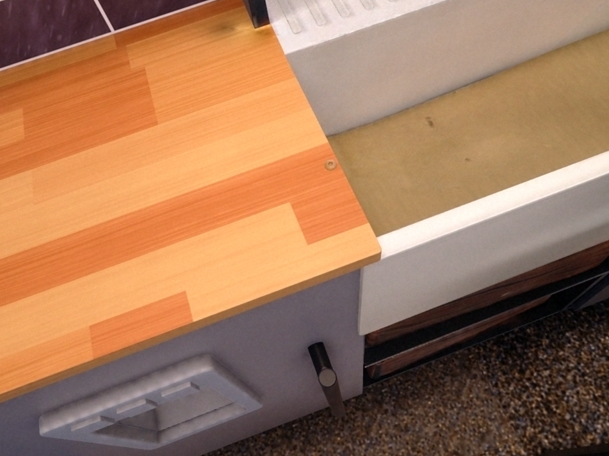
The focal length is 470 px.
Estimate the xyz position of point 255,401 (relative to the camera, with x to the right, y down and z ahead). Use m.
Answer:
(-0.044, 0.157, 0.426)

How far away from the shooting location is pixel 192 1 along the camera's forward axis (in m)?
0.352

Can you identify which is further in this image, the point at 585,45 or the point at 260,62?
the point at 585,45

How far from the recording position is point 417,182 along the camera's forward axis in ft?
1.232

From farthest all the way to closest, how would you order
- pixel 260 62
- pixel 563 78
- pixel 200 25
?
pixel 563 78
pixel 200 25
pixel 260 62

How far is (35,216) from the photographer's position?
281 millimetres

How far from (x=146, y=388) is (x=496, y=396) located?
573 mm

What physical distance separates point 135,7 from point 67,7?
4.6 cm

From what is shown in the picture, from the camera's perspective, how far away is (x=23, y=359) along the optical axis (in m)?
0.240

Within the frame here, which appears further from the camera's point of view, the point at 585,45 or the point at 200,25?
the point at 585,45

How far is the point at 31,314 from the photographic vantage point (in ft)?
0.824

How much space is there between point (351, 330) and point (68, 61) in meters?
0.297

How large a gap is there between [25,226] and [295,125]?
17.3 centimetres

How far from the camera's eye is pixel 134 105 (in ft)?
1.035

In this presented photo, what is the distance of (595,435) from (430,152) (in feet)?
1.755

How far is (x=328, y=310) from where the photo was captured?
31.6 cm

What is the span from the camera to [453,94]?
41.6cm

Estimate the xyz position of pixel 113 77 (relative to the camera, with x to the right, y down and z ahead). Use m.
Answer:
(-0.136, -0.107, 0.330)

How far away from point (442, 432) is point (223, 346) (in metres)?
0.502

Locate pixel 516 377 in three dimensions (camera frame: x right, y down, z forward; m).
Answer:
(0.314, 0.221, 0.707)

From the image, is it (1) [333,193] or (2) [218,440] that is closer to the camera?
(1) [333,193]

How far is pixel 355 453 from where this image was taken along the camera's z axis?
0.682 metres

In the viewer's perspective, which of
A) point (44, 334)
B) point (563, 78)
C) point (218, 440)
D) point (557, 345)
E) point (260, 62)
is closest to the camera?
point (44, 334)
